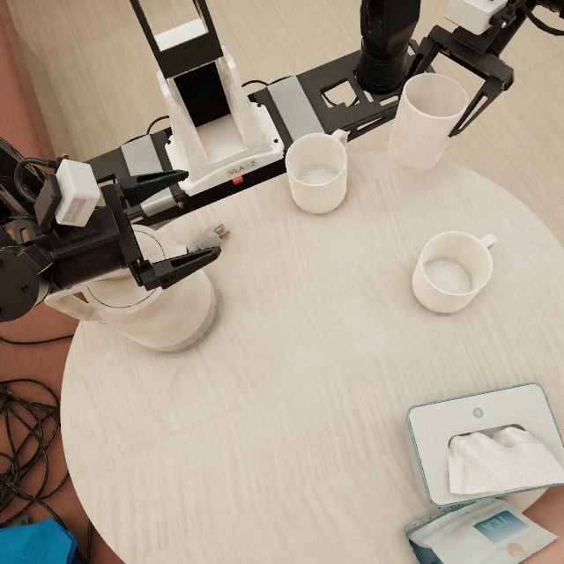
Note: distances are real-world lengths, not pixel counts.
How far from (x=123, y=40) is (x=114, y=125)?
1.399 ft

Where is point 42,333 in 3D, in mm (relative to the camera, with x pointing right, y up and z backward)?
(-558, -120, -1107)

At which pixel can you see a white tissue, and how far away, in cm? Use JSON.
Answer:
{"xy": [470, 471], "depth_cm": 52.6}

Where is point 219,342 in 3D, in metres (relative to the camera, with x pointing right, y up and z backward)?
(-0.095, -0.092, -0.722)

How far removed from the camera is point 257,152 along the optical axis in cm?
83.4

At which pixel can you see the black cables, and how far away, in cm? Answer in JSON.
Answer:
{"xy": [11, 490], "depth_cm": 97.1}

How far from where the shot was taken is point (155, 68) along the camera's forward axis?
75.68 inches

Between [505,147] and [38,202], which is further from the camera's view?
[505,147]

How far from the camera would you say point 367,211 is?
0.76 meters

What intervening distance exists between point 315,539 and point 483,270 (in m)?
0.42

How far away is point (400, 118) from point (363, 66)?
0.33m

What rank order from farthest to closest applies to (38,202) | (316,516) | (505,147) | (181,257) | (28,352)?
(505,147) > (28,352) > (316,516) > (181,257) > (38,202)

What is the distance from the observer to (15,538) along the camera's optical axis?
0.91 meters

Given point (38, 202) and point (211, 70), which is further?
point (211, 70)

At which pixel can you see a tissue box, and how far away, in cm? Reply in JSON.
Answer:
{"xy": [419, 474], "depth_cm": 57.2}

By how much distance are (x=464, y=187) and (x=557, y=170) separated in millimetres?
1040

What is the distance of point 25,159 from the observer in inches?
16.06

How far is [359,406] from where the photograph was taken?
26.26 inches

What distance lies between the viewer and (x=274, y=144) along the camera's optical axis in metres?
0.85

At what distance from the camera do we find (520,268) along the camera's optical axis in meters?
0.70

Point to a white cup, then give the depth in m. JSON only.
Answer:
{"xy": [317, 193], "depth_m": 0.705}
